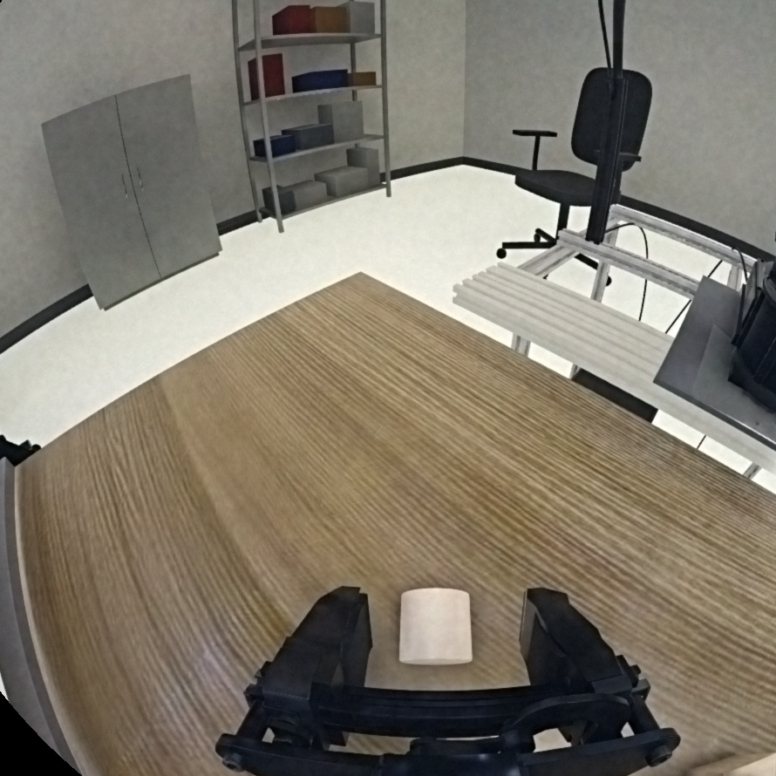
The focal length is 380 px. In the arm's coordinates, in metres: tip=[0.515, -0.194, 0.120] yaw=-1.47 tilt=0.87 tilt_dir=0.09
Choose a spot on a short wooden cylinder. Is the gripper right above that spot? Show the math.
Short wooden cylinder: at (425, 626)
Going straight down, the gripper lands at: (445, 627)
Offset right in the picture ≈ -0.008 m
Offset up in the picture ≈ 0.001 m
Picture right, in the arm's axes = (cos(yaw), sin(yaw)) = (cos(-1.47), sin(-1.47)) = (0.101, -0.995)
Picture up, in the arm's axes = (-sin(yaw), cos(yaw)) = (0.995, 0.101)
Move = offset right * picture right + offset up * picture up = -0.008 * (0.101, -0.995) + 0.001 * (0.995, 0.101) = (0.000, 0.008) m
New position = tip + move = (0.515, -0.194) + (0.000, 0.008) = (0.515, -0.186) m
Length of the move = sqrt(0.000^2 + 0.008^2) = 0.008 m
Lined up (within 0.02 m)? 0.008 < 0.02, so yes
